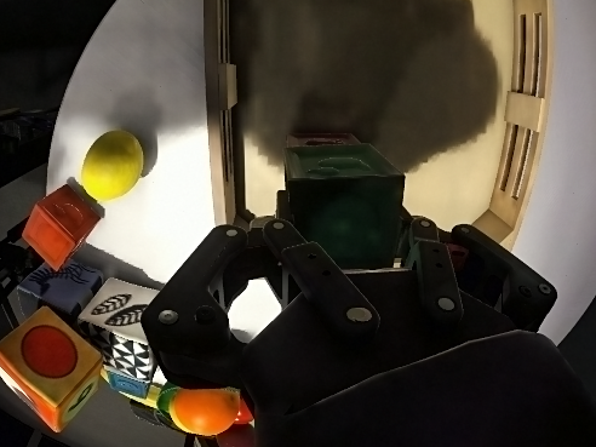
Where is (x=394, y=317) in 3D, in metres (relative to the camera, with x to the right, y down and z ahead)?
(0.027, 0.027, 0.079)

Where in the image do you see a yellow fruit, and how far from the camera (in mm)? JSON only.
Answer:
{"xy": [110, 150], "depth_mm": 183}

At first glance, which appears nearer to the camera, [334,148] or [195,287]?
[195,287]

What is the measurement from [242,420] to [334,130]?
335 mm

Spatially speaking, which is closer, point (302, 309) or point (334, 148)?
point (302, 309)

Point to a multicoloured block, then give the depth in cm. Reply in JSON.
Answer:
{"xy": [24, 359], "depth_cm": 15.1}

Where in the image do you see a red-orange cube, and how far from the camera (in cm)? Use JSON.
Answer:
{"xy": [61, 211], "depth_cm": 21.3}

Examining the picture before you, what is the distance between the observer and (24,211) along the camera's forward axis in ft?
3.272

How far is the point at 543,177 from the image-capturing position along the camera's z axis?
276 millimetres

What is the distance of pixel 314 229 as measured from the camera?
141 millimetres

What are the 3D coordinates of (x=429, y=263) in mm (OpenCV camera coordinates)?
(43, 13, 91)

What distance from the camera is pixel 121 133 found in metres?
0.193

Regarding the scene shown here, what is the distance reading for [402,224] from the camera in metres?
0.133

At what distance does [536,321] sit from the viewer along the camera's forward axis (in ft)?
0.268

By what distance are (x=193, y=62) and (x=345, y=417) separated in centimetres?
24.2

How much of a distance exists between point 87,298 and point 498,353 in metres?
0.331

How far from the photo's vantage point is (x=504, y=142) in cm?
24.5

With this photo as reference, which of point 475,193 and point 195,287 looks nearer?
point 195,287

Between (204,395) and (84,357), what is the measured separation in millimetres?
122

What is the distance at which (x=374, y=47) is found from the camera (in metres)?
0.202
